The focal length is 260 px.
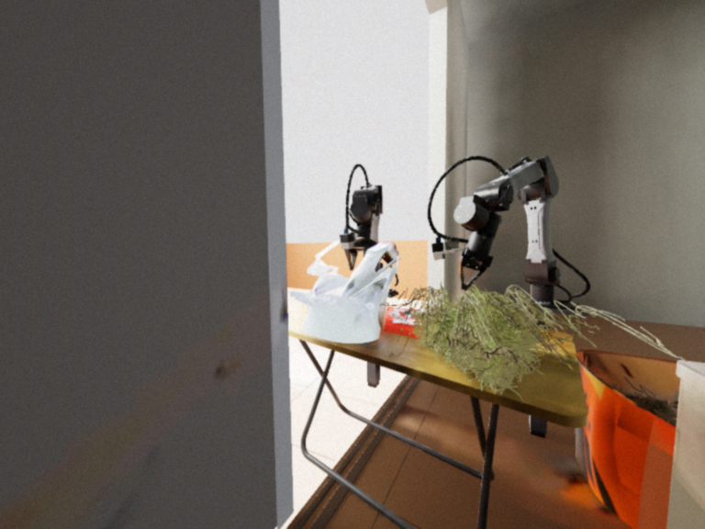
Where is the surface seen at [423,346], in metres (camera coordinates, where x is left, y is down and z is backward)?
(-0.154, 0.178, -0.558)

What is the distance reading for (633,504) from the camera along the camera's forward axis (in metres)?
0.566

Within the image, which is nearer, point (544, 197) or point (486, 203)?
point (486, 203)

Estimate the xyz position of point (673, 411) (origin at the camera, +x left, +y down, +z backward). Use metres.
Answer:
(-0.812, 0.373, -0.652)

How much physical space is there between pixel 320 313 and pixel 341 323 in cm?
5.7

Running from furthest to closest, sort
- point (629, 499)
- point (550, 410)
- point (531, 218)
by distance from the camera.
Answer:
point (531, 218) > point (629, 499) > point (550, 410)

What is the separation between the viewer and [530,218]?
80.7cm

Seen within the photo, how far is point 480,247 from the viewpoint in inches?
25.37

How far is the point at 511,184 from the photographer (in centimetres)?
66.3

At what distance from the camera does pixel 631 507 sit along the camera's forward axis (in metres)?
0.572

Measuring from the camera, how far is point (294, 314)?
84.1 centimetres

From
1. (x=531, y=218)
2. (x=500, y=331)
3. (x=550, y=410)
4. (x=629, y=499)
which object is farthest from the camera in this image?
(x=531, y=218)

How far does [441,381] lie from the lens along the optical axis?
42.6 centimetres

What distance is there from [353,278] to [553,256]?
0.653m

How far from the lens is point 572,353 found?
51.6 cm

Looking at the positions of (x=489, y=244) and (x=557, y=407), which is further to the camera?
(x=489, y=244)

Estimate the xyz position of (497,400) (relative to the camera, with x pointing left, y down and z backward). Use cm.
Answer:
(-21.1, 19.8, -37.4)

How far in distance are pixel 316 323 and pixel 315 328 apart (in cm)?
1.3

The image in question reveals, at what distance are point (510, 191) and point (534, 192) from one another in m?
0.225

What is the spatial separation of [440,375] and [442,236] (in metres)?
0.375

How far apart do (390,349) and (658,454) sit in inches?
22.49

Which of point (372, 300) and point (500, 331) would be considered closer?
point (500, 331)

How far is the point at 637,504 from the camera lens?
55.9 cm
